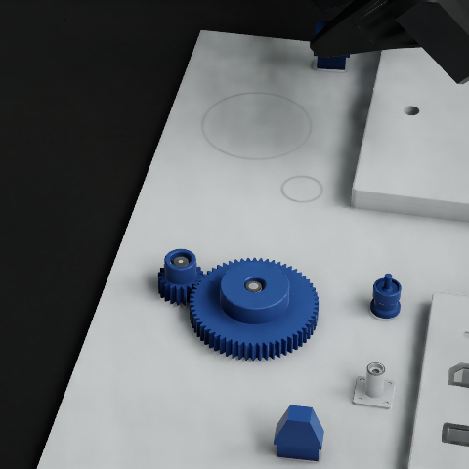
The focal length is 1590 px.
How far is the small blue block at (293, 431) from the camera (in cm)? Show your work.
Real size ≈ 2.1 cm
Edge pixels: (275, 429), (323, 435)
Size in pixels = sqrt((323 - 275)^2 + (435 - 429)^2) = 48 px
Depth = focal length * real size / size in pixels = 1590 * 2.1 / 48 = 69.6 cm
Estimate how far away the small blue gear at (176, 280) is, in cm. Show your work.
Real size ≈ 2.6 cm
Edge pixels: (169, 299), (190, 251)
Size in pixels = sqrt((190 - 169)^2 + (299 - 251)^2) = 52 px
Depth = focal length * real size / size in pixels = 1590 * 2.6 / 52 = 79.5 cm
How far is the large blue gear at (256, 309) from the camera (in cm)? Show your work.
Real size ≈ 6.2 cm
Edge pixels: (189, 309), (318, 309)
Size in pixels = 318 - 189 = 129 px
Depth = focal length * real size / size in pixels = 1590 * 6.2 / 129 = 76.4 cm
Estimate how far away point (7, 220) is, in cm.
84.4
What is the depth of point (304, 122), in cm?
89.4
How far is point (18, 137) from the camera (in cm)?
90.0
